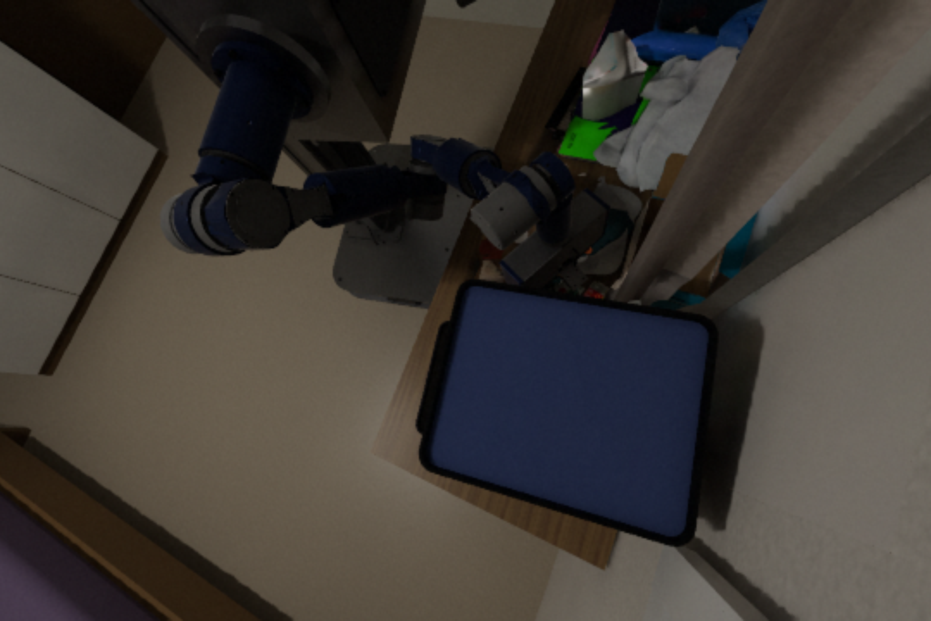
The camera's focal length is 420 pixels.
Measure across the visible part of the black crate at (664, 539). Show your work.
Actual size ≈ 18.0 cm
Edges: (554, 510), (587, 296)
Apparent size = √((587 − 554)² + (510 − 296)²) = 217 px
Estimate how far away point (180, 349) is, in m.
1.85
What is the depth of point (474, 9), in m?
1.82
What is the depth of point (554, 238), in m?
0.52
